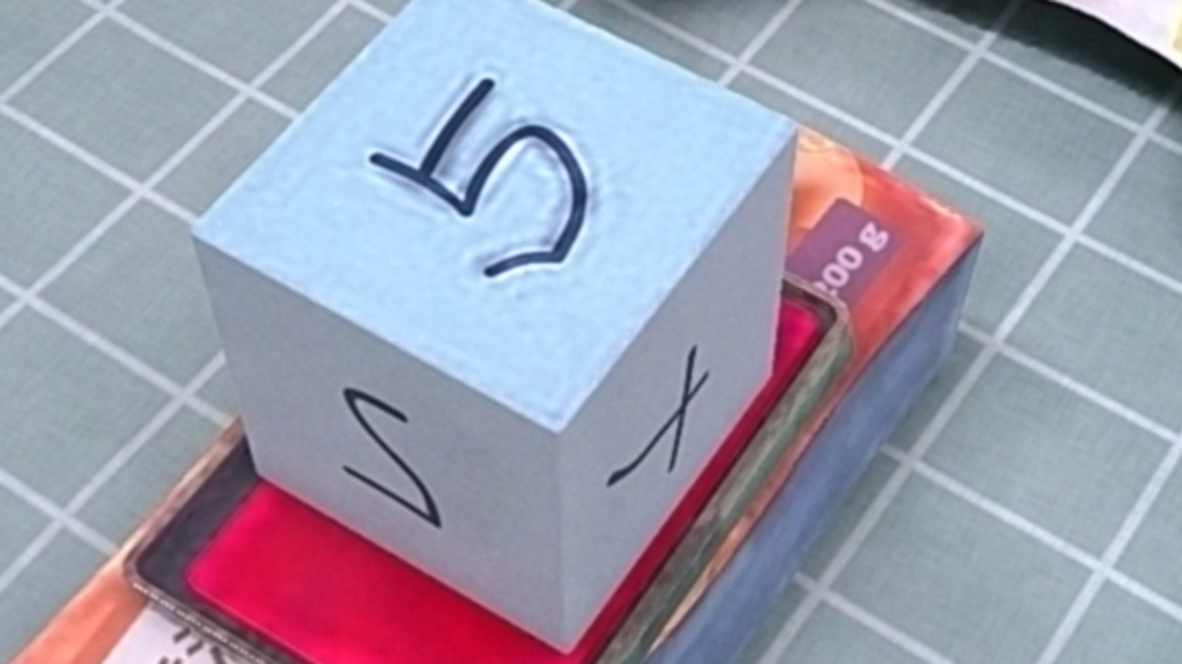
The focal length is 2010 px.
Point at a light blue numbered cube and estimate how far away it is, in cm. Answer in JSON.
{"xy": [507, 321], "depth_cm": 29.5}
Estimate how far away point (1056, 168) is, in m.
0.482
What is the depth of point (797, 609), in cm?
41.5
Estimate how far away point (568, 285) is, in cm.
29.9
